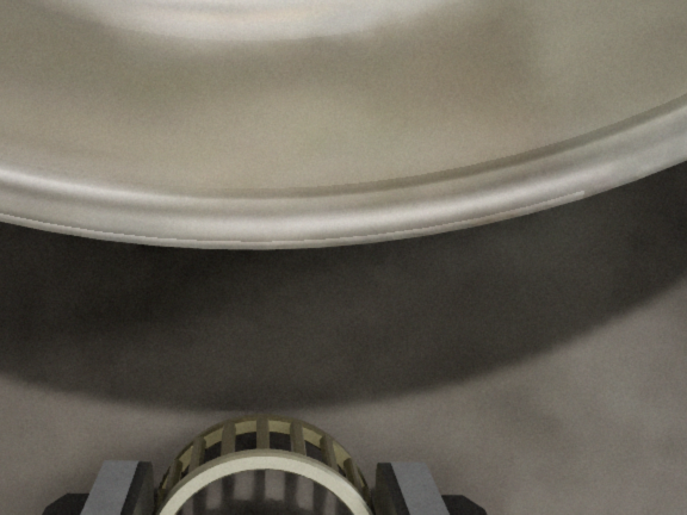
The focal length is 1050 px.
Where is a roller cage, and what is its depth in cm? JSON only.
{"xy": [259, 459], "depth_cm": 14.0}
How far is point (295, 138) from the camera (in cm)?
12.2
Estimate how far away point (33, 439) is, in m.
0.164
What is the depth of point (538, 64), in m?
0.127
